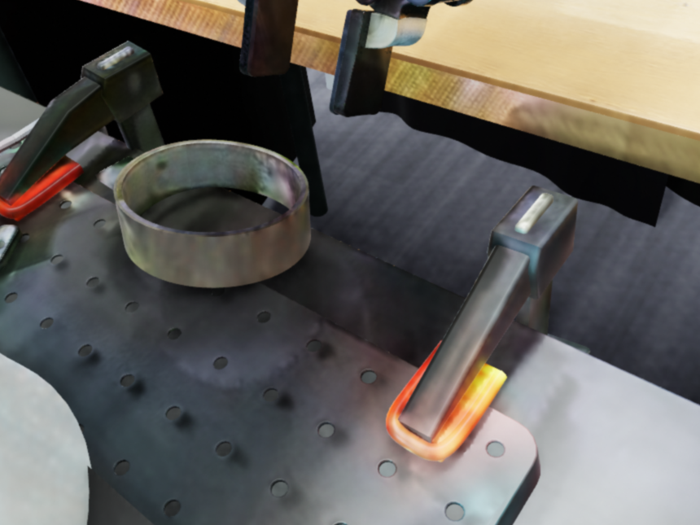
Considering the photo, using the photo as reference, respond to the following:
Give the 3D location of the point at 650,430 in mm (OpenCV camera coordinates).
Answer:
(102, 57, 262)

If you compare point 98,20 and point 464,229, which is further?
point 464,229

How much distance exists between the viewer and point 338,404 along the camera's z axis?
0.877 ft

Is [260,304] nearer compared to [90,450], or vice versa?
[90,450]

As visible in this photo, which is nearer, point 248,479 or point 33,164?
point 248,479

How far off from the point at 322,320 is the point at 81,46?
0.907 meters

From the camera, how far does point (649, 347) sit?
126.5 cm

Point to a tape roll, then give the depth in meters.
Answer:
[225,168], 0.363 meters

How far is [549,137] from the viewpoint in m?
0.380

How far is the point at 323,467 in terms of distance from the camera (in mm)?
252

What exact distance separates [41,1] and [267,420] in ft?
2.945

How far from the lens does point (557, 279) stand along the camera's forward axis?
1.382m

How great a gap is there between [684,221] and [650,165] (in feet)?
3.890

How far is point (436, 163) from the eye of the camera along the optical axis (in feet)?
5.348

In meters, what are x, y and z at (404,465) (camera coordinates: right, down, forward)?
(0.018, 0.066, 0.249)

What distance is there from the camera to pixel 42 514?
0.189 meters

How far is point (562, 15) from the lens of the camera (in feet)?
1.330

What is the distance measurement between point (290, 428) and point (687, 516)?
13.0 cm
